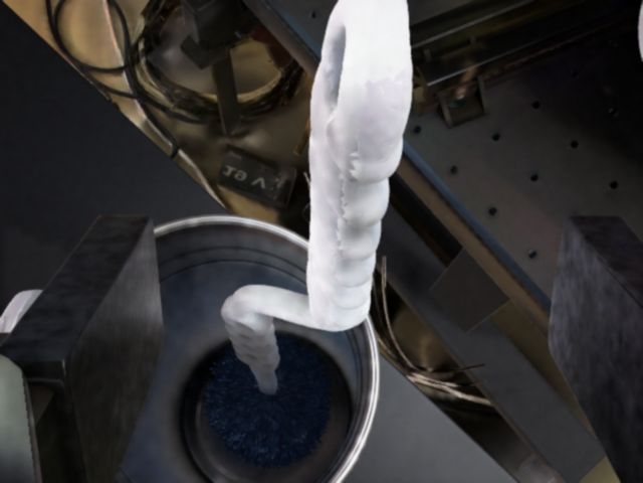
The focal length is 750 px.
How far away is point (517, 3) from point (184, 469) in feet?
0.959

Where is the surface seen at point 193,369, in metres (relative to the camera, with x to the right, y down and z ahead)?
(-0.070, 0.070, 0.409)

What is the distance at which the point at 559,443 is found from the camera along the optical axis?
3.341ft

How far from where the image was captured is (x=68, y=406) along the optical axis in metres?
0.070

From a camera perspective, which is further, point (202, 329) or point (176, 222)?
point (202, 329)

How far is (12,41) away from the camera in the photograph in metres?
0.468

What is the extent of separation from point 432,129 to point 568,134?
7.5 centimetres

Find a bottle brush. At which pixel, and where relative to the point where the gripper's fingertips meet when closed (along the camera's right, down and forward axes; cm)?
(261,409), offset (-3.2, 6.9, 22.0)

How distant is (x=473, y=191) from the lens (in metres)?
0.402

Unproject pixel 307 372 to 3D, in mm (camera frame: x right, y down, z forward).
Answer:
(-6, 59, 337)

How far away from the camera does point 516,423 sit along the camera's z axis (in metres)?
1.025

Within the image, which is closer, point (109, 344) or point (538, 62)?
point (109, 344)

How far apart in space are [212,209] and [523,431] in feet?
2.394

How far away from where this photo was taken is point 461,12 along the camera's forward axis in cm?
39.1

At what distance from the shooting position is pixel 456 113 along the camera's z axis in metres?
0.414

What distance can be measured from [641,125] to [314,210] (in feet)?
1.117

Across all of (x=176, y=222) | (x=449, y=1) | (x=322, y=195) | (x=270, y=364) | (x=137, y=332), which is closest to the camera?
(x=137, y=332)

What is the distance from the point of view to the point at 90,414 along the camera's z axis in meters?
0.075
